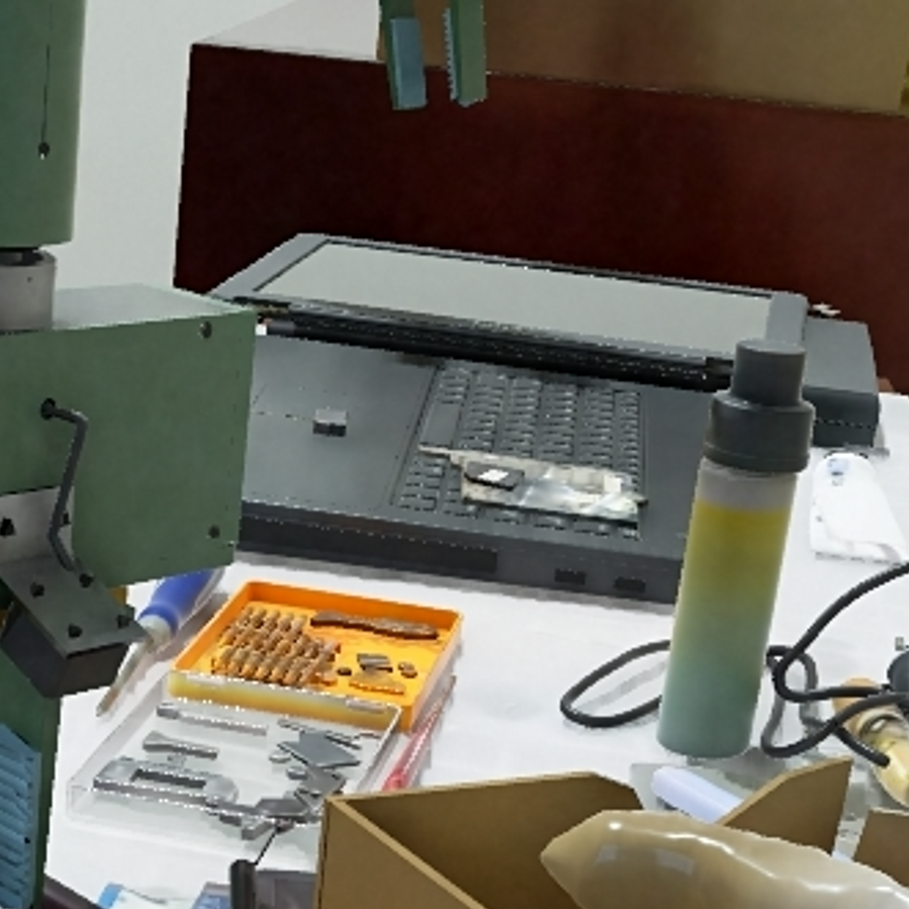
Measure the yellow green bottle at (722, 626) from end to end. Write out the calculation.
Actual span ≈ 10.4 cm
Edges: (700, 760), (748, 472)
Span in pixels = √((748 − 700)² + (760 − 472)²) = 292 px
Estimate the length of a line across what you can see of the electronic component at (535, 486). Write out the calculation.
Actual span ≈ 8.4 cm
Edges: (461, 476), (647, 503)
Span in pixels = √((647 − 461)² + (503 − 476)²) = 188 px
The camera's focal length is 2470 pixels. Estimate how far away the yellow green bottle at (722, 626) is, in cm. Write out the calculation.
Distance from the camera = focal length × actual span / span in pixels = 2470 × 10.4 / 292 = 88.0 cm
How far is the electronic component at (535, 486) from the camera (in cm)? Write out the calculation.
Distance from the camera = focal length × actual span / span in pixels = 2470 × 8.4 / 188 = 110.4 cm
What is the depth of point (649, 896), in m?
0.520
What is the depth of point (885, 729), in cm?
86.6
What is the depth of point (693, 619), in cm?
85.7
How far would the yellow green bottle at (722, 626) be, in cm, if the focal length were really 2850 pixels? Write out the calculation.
Distance from the camera = focal length × actual span / span in pixels = 2850 × 10.4 / 292 = 101.5 cm
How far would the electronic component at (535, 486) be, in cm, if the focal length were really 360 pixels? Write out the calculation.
Distance from the camera = focal length × actual span / span in pixels = 360 × 8.4 / 188 = 16.1 cm
